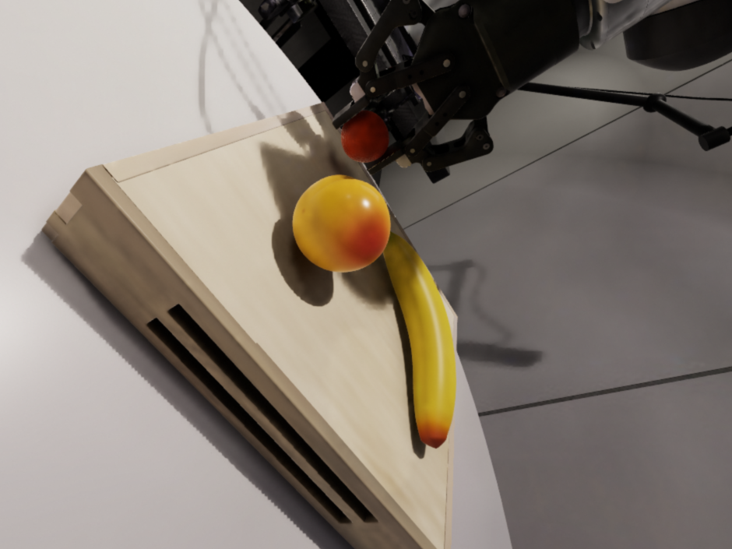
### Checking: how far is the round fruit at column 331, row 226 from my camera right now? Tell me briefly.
The round fruit at column 331, row 226 sits 19cm from the camera.

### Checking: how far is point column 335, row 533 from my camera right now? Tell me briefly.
Point column 335, row 533 sits 23cm from the camera.

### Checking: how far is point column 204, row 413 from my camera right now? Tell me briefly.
Point column 204, row 413 sits 18cm from the camera.

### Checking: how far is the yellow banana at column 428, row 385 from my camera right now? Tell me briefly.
The yellow banana at column 428, row 385 sits 26cm from the camera.

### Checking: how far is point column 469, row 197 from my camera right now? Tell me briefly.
Point column 469, row 197 sits 192cm from the camera.

